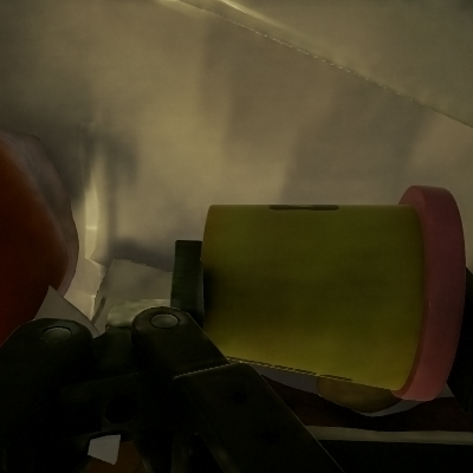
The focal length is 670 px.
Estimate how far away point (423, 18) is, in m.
0.083
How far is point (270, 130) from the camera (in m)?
0.199
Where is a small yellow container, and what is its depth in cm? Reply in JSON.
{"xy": [338, 303], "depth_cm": 14.5}
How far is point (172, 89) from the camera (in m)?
0.190
